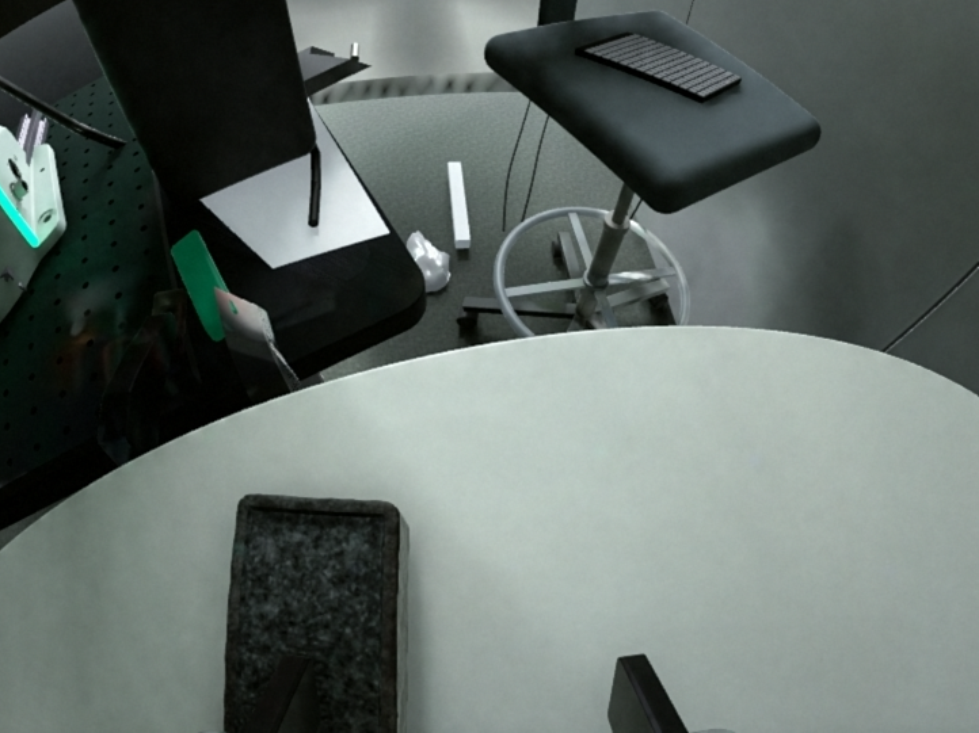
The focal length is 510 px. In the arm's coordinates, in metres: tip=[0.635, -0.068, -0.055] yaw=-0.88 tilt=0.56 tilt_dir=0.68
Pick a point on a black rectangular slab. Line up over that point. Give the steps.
Black rectangular slab: pixel (202, 102)
Going straight down, the gripper lands at: (462, 661)
Gap right in the picture ≈ -0.156 m
Gap up in the picture ≈ 0.277 m
Picture right, in the arm's axes = (cos(yaw), sin(yaw)) = (cos(-0.88), sin(-0.88)) = (0.637, -0.771)
Picture up, in the arm's axes = (-sin(yaw), cos(yaw)) = (0.771, 0.637)
Move = gap right * picture right + gap up * picture up = -0.156 * (0.637, -0.771) + 0.277 * (0.771, 0.637) = (0.114, 0.297) m
New position = tip + move = (0.635, -0.068) + (0.114, 0.297) = (0.749, 0.229) m
Distance to move = sqrt(0.114^2 + 0.297^2) = 0.318 m
Lined up to begin with (within 0.02 m)? 0.318 >= 0.02, so no
